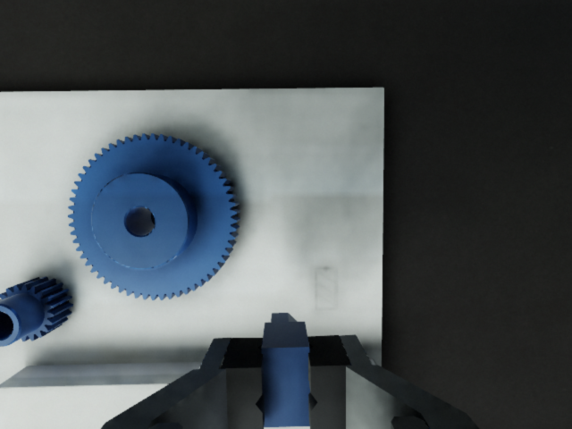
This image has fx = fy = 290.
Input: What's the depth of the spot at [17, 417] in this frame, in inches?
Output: That's 4.3 inches.
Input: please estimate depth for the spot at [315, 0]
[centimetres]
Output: Around 11.8 centimetres.
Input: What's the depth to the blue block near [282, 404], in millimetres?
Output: I'd estimate 73 millimetres.
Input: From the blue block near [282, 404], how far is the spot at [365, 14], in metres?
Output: Best guess: 0.142 metres.
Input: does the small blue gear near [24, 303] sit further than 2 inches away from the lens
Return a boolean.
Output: True
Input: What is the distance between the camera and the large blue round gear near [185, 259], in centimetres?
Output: Looks like 10.9 centimetres.
